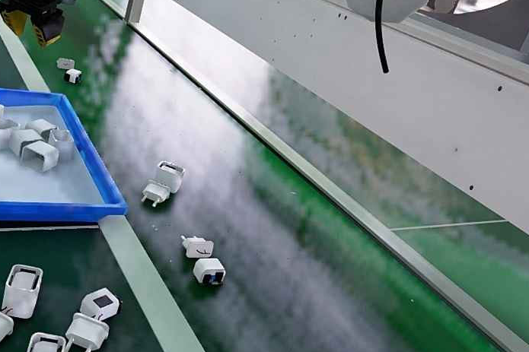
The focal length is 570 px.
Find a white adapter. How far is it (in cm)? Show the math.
Position in the image: (17, 299)
Opposite edges: (15, 317), (27, 266)
Size in pixels = √((27 - 15)² + (317 - 266)²) = 52 px
Physical size ≈ 4.9 cm
Depth = focal length · physical size / size in pixels = 570 · 4.9 / 52 = 53.7 cm
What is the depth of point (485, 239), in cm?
98.5
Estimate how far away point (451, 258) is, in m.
0.885
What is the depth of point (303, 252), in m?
0.795
